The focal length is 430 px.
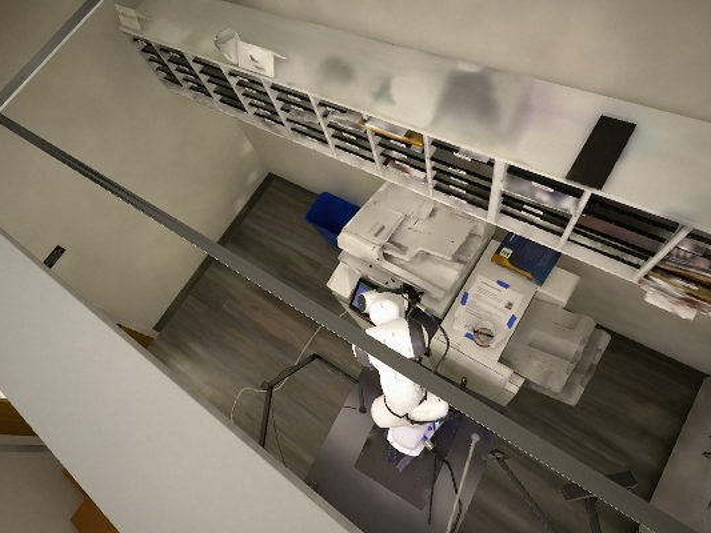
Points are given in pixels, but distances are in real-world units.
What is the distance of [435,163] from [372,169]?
0.361m

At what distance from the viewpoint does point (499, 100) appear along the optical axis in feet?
4.623

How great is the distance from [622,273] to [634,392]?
58.15 inches

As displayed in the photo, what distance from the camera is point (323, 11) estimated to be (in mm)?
1662

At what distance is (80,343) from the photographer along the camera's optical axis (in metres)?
0.741

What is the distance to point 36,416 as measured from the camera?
2.303 feet

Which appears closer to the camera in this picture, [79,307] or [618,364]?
[79,307]

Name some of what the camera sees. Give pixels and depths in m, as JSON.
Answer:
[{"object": "cabinet door", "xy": [706, 420], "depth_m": 2.222}, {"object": "white paper sheet", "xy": [470, 312], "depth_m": 1.976}, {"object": "folded card", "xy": [251, 57], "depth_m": 1.686}, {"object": "black rectangular slab", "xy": [611, 131], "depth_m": 1.276}, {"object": "copier document feeder", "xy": [440, 247], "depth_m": 1.896}]

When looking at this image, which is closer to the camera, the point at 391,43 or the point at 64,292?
the point at 64,292

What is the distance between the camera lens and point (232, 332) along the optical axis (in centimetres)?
329.6

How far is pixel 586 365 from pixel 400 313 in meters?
1.036

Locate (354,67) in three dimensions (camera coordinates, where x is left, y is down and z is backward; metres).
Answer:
(0.007, -0.737, -1.606)

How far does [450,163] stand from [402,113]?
23.7 cm

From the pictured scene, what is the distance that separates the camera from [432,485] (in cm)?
167.9

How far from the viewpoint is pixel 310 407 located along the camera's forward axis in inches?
116.24

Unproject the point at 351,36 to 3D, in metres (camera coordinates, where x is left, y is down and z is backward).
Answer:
(0.018, -0.886, -1.673)

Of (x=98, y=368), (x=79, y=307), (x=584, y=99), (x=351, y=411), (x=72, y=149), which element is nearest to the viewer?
(x=98, y=368)

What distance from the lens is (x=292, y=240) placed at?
138.08 inches
